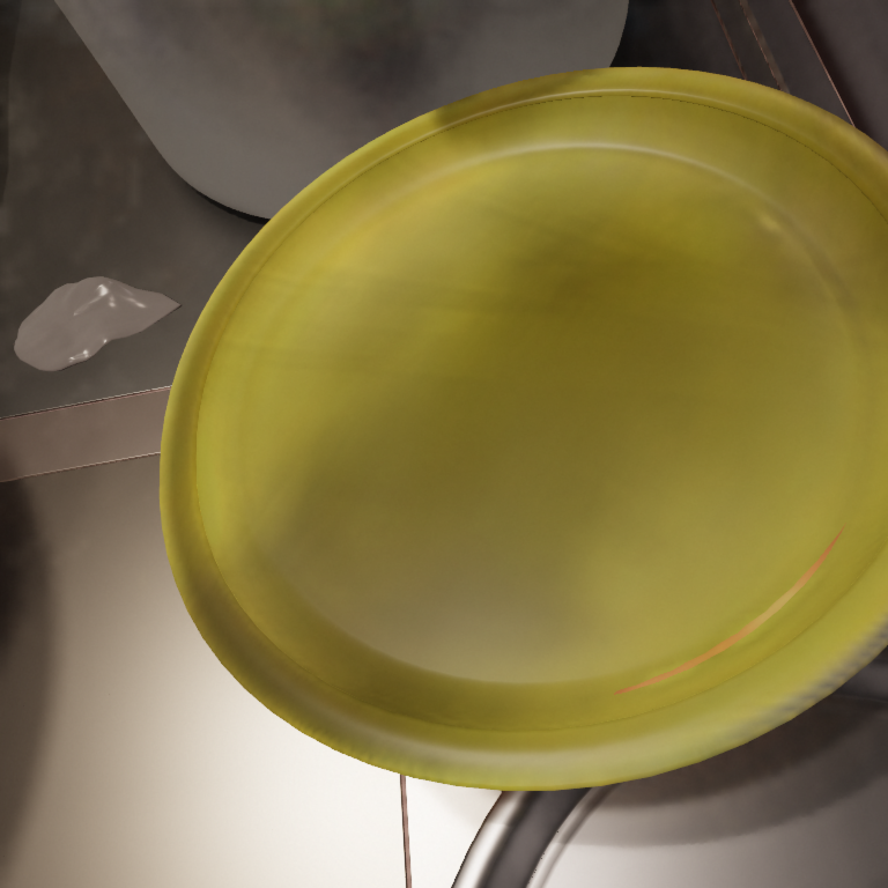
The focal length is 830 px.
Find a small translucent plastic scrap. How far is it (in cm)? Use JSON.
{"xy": [69, 332], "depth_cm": 47.5}
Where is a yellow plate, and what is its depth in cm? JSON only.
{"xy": [754, 626], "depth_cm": 21.4}
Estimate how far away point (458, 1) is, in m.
0.377
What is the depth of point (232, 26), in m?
0.370
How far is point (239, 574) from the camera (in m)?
0.257
